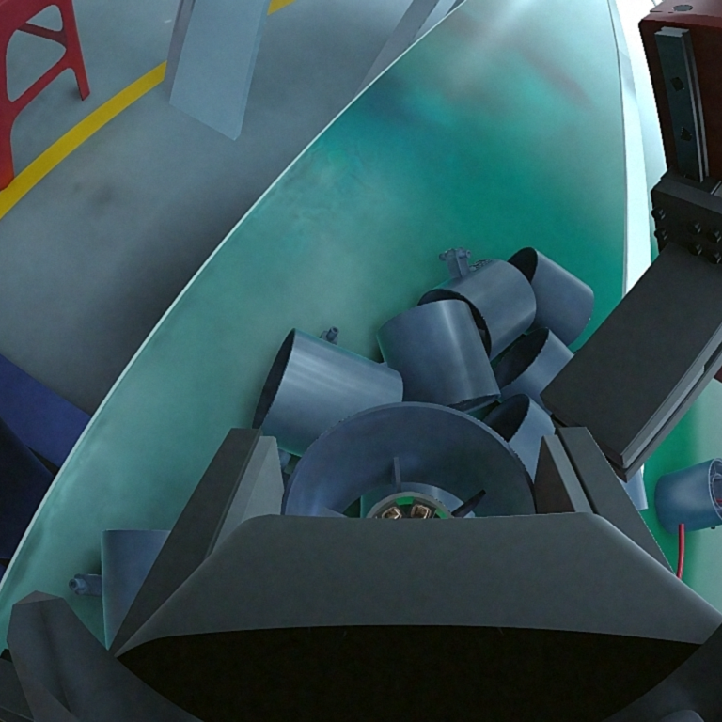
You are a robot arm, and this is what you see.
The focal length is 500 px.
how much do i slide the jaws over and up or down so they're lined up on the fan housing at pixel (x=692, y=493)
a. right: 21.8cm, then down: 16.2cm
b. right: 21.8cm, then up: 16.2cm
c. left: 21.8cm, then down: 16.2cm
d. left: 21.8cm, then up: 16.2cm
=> a
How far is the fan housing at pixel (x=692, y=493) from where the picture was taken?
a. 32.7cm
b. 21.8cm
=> a
